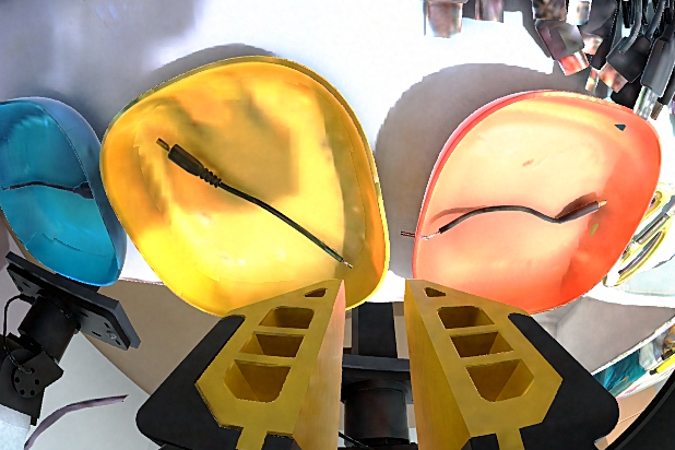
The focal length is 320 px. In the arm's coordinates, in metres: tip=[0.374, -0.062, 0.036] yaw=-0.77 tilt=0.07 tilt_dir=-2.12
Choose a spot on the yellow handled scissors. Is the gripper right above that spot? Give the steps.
Yellow handled scissors: pixel (665, 220)
Where the gripper would land: (369, 192)
Gap right in the picture ≈ 0.234 m
Gap up in the picture ≈ -0.037 m
Picture right, in the arm's axes = (cos(yaw), sin(yaw)) = (cos(-0.77), sin(-0.77)) = (0.718, -0.696)
Picture up, in the arm's axes = (-sin(yaw), cos(yaw)) = (0.696, 0.718)
Move = gap right · picture right + gap up · picture up = 0.234 · (0.718, -0.696) + (-0.037) · (0.696, 0.718) = (0.142, -0.189) m
Goal = tip + move = (0.374, -0.062) + (0.142, -0.189) = (0.516, -0.251) m
Length of the move = √(0.142² + (-0.189)²) = 0.236 m
Lined up (within 0.02 m)? 0.236 ≥ 0.02, so no
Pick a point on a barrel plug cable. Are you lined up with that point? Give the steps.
Barrel plug cable: pixel (186, 160)
Where the gripper would land: (369, 192)
Gap right in the picture ≈ -0.091 m
Gap up in the picture ≈ 0.016 m
Picture right, in the arm's axes = (cos(yaw), sin(yaw)) = (cos(-0.77), sin(-0.77)) = (0.718, -0.696)
Picture up, in the arm's axes = (-sin(yaw), cos(yaw)) = (0.696, 0.718)
Move = gap right · picture right + gap up · picture up = -0.091 · (0.718, -0.696) + 0.016 · (0.696, 0.718) = (-0.054, 0.075) m
Goal = tip + move = (0.374, -0.062) + (-0.054, 0.075) = (0.320, 0.013) m
Length of the move = √((-0.054)² + 0.075²) = 0.092 m
Lined up (within 0.02 m)? 0.092 ≥ 0.02, so no
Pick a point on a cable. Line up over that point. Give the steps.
Cable: pixel (595, 204)
Where the gripper would land: (369, 192)
Gap right in the picture ≈ 0.136 m
Gap up in the picture ≈ -0.016 m
Picture right, in the arm's axes = (cos(yaw), sin(yaw)) = (cos(-0.77), sin(-0.77)) = (0.718, -0.696)
Picture up, in the arm's axes = (-sin(yaw), cos(yaw)) = (0.696, 0.718)
Move = gap right · picture right + gap up · picture up = 0.136 · (0.718, -0.696) + (-0.016) · (0.696, 0.718) = (0.087, -0.106) m
Goal = tip + move = (0.374, -0.062) + (0.087, -0.106) = (0.461, -0.168) m
Length of the move = √(0.087² + (-0.106)²) = 0.137 m
Lined up before moving (within 0.02 m)? 0.137 ≥ 0.02, so no
